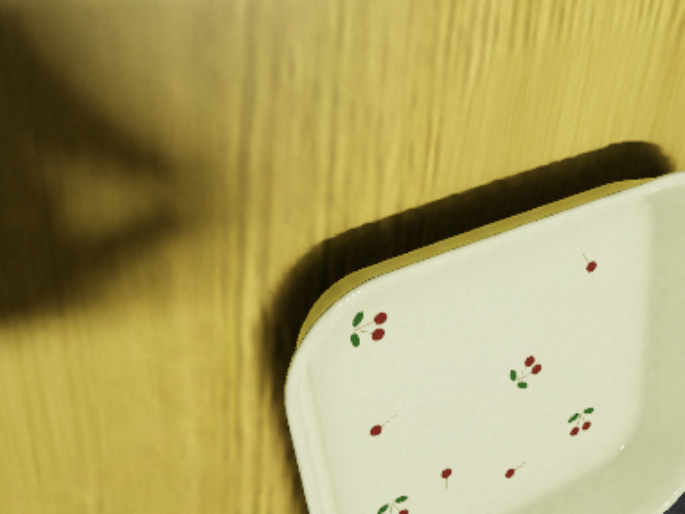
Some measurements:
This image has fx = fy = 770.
Which is closer: the surface at column 96, row 18, the white square plate at column 448, row 398? Format: JSON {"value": "surface at column 96, row 18"}
Tell me by how much the surface at column 263, row 471 is farther from the camera than the surface at column 430, row 124. In millimetres, please. Format: JSON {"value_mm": 32}
Is distance camera to the surface at column 579, row 315 smaller than 600mm? Format: JSON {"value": true}
What's the z-distance of the surface at column 164, row 239 from the camera, in millimetres? Format: JSON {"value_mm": 185}
Guess how far the surface at column 257, row 365 is from the lens. In millimetres, please. Format: JSON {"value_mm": 212}
Checking: how far is the surface at column 81, row 261 from my camera right now, in millimetres? Format: JSON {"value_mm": 180}
Give me the direct distance from the white square plate at column 448, row 398 to the surface at column 81, row 261. In millimetres, please. Format: JSON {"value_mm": 121}
